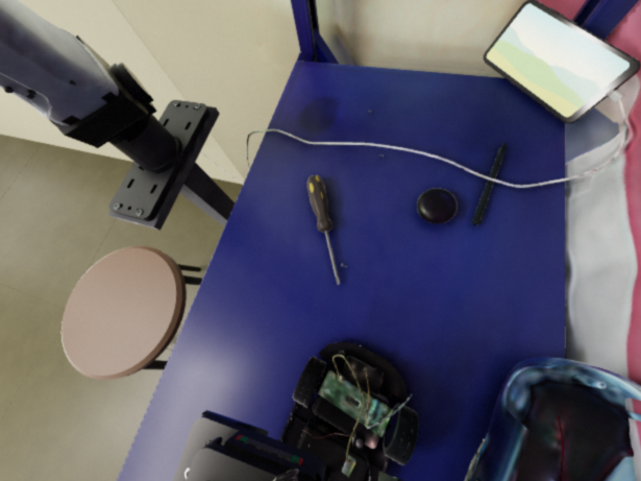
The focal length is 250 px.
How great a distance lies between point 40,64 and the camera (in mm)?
171

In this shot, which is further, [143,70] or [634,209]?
[143,70]

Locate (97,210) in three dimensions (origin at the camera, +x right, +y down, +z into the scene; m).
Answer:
(-1.174, -0.159, 1.320)

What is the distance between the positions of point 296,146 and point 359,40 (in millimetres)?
280

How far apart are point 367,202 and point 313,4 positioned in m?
0.342

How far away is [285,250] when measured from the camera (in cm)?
32.3

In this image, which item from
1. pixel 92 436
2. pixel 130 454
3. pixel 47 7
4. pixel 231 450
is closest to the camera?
pixel 231 450

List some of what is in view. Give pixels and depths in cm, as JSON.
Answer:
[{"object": "charging phone", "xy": [570, 58], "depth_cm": 30.9}, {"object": "black electronic gadget", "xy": [360, 395], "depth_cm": 21.9}, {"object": "screwdriver", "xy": [320, 203], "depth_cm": 31.6}, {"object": "thin black rod", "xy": [477, 218], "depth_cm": 29.7}, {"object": "white charging cable", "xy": [619, 96], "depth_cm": 28.8}]

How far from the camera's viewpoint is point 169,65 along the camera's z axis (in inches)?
26.23

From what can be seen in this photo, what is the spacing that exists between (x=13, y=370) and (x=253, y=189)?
5.170 ft

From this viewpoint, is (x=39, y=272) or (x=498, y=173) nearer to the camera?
(x=498, y=173)

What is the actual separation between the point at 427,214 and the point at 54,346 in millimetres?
1604

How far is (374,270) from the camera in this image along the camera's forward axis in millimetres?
300

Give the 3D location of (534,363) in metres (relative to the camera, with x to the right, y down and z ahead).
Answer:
(0.179, 0.103, 0.212)

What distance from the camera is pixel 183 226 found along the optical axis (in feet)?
4.005

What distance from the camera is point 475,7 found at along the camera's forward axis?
1.259ft

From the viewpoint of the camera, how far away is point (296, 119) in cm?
39.1

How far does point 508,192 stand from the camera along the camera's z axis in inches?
12.25
